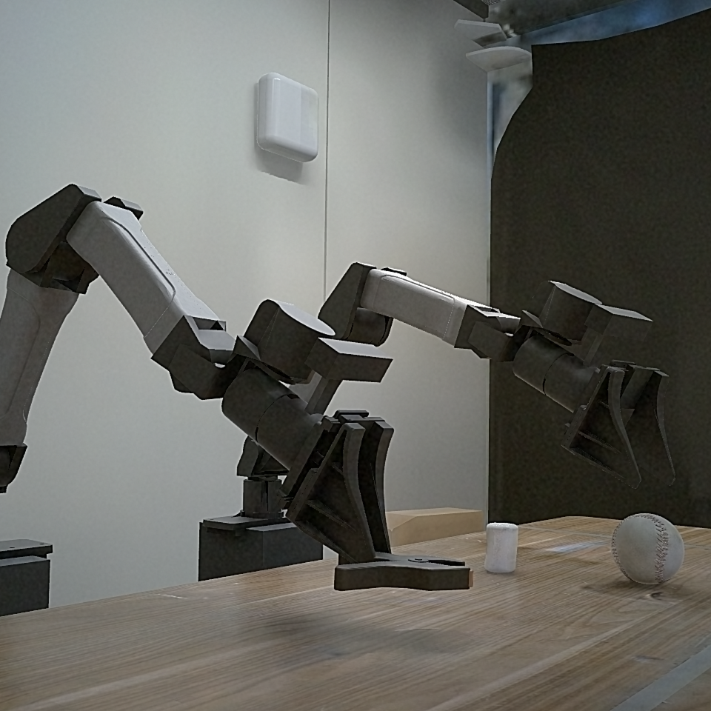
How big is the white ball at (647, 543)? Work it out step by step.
Real size ≈ 7.3 cm
Endpoints: (647, 513), (647, 584)
Size in pixels = 584 - 513 = 71 px
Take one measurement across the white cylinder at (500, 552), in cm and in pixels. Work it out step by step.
Real size ≈ 5.5 cm
Endpoints: (500, 573), (502, 522)
Size in pixels = √((502 - 500)² + (573 - 522)²) = 51 px
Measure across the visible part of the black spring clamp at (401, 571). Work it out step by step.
Real size ≈ 11.3 cm
Endpoints: (334, 571), (474, 571)
Size in pixels = 474 - 334 = 140 px
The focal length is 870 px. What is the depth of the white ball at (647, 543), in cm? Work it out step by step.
Depth = focal length · real size / size in pixels = 870 · 7.3 / 71 = 89.5 cm
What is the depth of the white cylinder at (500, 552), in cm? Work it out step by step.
Depth = focal length · real size / size in pixels = 870 · 5.5 / 51 = 93.8 cm
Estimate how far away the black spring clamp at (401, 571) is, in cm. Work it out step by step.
Depth = focal length · real size / size in pixels = 870 · 11.3 / 140 = 70.2 cm
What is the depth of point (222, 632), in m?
0.690
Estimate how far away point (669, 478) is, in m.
0.944
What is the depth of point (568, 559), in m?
1.070
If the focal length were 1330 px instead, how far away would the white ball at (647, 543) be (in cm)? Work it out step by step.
Depth = focal length · real size / size in pixels = 1330 · 7.3 / 71 = 136.7 cm
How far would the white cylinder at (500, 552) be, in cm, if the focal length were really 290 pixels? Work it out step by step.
Depth = focal length · real size / size in pixels = 290 · 5.5 / 51 = 31.3 cm
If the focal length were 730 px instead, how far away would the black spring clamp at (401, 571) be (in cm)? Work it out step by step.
Depth = focal length · real size / size in pixels = 730 · 11.3 / 140 = 58.9 cm
